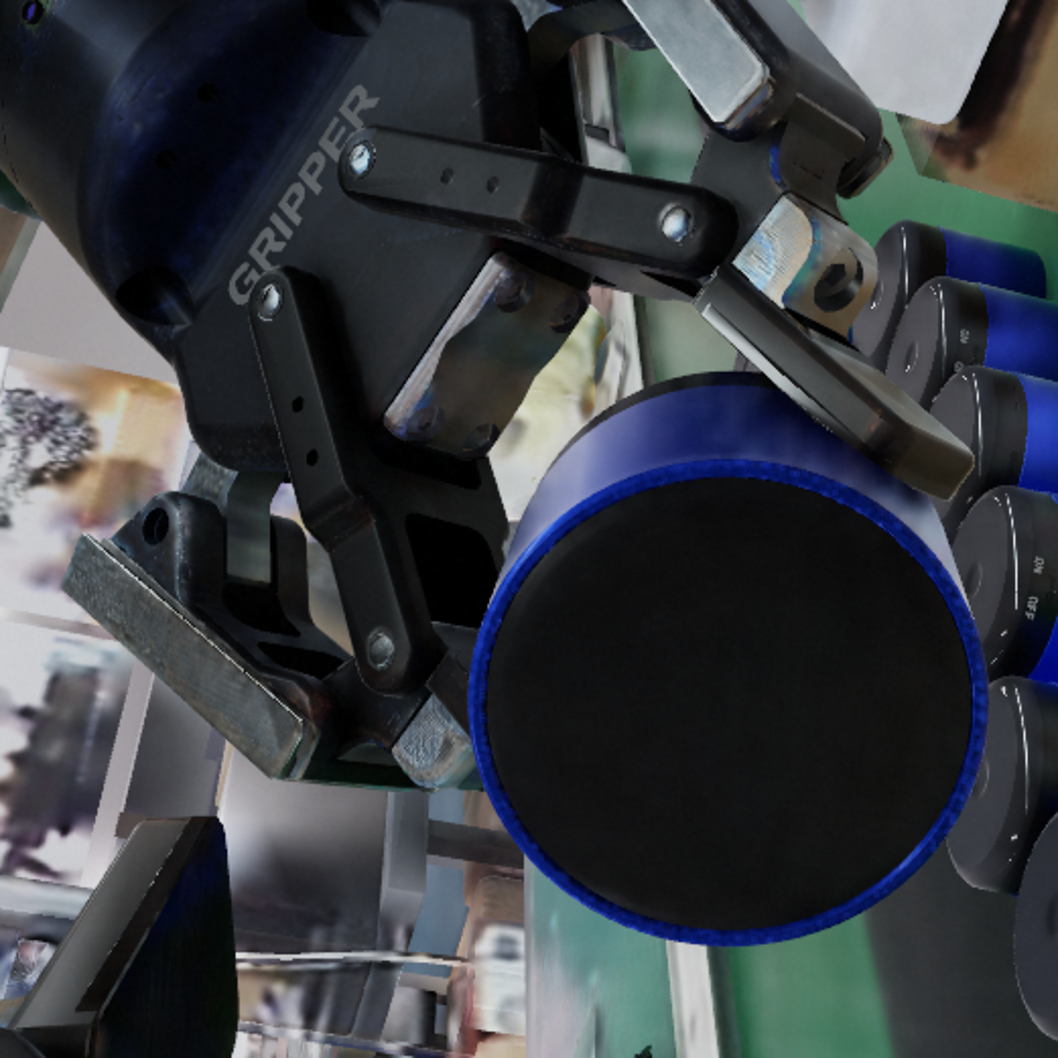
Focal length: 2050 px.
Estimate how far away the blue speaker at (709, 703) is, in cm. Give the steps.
Real size: about 6.2 cm
Edges: (570, 895), (881, 468)
Apparent size = sqrt((881 - 570)^2 + (895 - 468)^2) = 528 px
Distance from the camera = focal length * real size / apparent size = 2050 * 6.2 / 528 = 24.1 cm
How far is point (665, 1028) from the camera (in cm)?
99.4
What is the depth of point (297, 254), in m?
0.31
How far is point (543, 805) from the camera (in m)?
0.23
